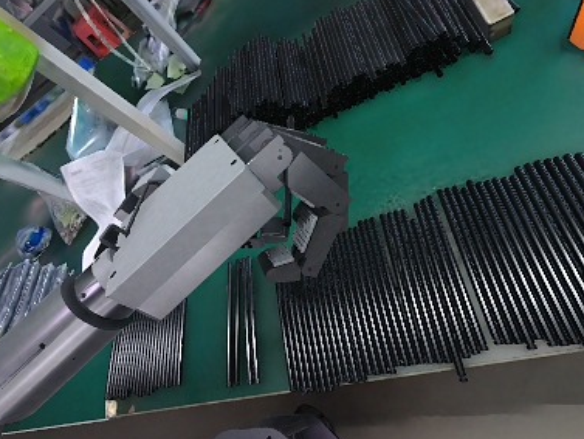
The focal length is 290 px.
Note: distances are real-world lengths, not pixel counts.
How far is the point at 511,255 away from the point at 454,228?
58mm

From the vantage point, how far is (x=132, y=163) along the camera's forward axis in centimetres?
66.4

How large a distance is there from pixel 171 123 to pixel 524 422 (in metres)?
1.156

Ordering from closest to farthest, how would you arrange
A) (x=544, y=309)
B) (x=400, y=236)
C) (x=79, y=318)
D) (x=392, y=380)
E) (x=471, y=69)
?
(x=79, y=318) → (x=544, y=309) → (x=400, y=236) → (x=471, y=69) → (x=392, y=380)

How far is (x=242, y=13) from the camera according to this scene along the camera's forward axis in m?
0.776

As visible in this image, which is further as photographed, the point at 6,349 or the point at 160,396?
the point at 160,396

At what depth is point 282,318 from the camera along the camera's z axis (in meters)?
0.381

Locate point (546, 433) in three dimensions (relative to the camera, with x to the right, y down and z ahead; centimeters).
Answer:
(63.2, 53.0, 69.3)

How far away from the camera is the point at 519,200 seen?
29.8cm

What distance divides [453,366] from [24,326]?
346mm

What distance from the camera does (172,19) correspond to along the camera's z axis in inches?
37.60

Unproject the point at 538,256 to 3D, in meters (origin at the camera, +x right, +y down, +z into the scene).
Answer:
(0.240, 0.036, 0.273)

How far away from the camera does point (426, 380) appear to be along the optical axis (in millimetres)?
853

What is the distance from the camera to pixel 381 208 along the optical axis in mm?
379

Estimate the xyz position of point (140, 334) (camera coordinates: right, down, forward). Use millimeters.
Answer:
(-254, 194, 500)

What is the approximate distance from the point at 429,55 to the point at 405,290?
32.7cm

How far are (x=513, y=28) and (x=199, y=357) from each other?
63.2 centimetres

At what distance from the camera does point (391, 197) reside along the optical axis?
1.241 ft

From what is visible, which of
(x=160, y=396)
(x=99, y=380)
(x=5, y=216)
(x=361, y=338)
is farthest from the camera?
(x=5, y=216)

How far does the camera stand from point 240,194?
0.158 meters

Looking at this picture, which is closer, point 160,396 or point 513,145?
point 513,145

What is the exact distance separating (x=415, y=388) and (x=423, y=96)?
33.02 inches
